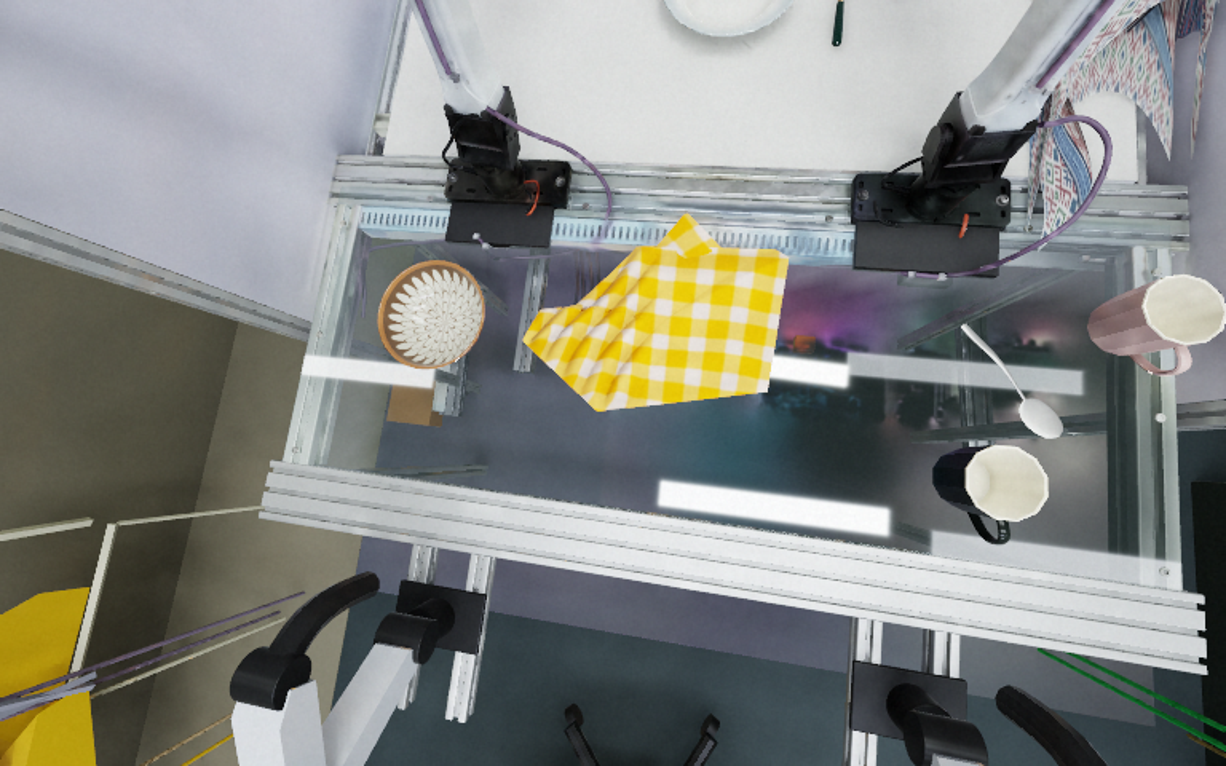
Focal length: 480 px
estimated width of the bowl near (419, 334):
15.6 centimetres
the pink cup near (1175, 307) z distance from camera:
57.3 centimetres
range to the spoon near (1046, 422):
60.8 centimetres
